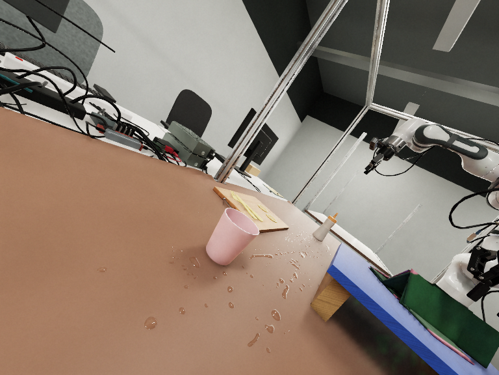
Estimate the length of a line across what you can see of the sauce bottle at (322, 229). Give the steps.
Real size: about 13.9 cm
Endpoints: (316, 239), (329, 219)
Size in the image = sqrt((329 - 316)^2 + (239 - 219)^2) = 24 px
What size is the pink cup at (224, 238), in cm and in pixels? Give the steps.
Real size: about 10.5 cm
Endpoints: (208, 255), (247, 216)
Size in the image = sqrt((247 - 208)^2 + (255 - 216)^2) = 55 px
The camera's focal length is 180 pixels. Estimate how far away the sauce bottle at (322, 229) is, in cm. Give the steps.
Distance from the camera = focal length * real size / size in the image = 180 * 13.9 / 24 = 104.2 cm
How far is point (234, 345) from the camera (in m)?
0.217
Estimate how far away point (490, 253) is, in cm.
36.3
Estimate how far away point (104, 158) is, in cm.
40.0
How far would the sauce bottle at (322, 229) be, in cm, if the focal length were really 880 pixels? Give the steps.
Distance from the camera = focal length * real size / size in the image = 880 * 13.9 / 24 = 509.7 cm
